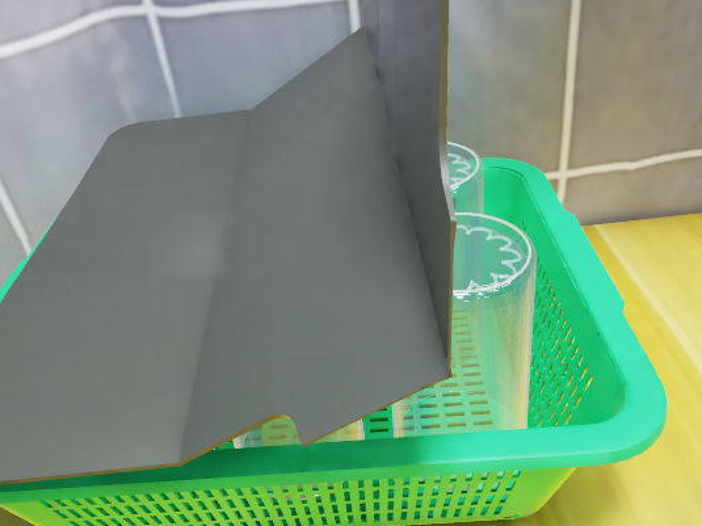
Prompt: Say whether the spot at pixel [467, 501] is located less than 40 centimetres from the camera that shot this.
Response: Yes

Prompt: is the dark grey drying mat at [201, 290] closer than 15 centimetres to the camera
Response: No

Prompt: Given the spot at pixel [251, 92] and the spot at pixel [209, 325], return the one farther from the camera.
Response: The spot at pixel [251, 92]

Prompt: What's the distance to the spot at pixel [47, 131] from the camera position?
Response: ~45.3 centimetres

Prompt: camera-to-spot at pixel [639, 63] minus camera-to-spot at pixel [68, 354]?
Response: ~21.9 centimetres

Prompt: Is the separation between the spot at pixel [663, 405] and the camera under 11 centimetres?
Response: No

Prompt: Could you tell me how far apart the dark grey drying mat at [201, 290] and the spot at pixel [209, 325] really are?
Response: ~2.7 centimetres

